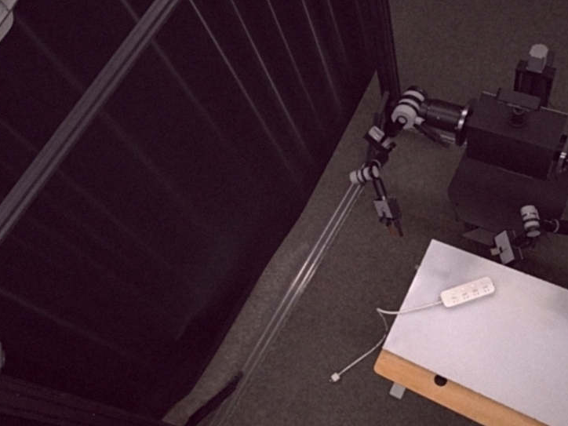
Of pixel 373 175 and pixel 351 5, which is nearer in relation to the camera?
pixel 373 175

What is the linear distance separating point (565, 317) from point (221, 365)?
170.9cm

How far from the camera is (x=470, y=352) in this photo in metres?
2.39

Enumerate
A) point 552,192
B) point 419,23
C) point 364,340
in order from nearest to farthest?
point 552,192, point 364,340, point 419,23

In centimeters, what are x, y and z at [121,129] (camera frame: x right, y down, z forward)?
(-56.0, -29.0, 218.5)

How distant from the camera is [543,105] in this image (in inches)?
98.63

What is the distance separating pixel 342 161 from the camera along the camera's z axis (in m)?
3.62

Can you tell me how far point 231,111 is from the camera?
2650 mm

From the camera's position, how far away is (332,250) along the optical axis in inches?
133.90

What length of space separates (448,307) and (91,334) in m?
1.39

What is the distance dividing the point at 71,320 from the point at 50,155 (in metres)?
0.95

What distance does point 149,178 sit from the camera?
2.36 metres

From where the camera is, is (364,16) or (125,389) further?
(364,16)

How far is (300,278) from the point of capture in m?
3.36

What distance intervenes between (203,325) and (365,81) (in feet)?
5.62

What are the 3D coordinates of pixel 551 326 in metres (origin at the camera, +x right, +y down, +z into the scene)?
(1.006, 0.427, 2.359)

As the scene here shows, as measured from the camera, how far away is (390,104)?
11.008ft
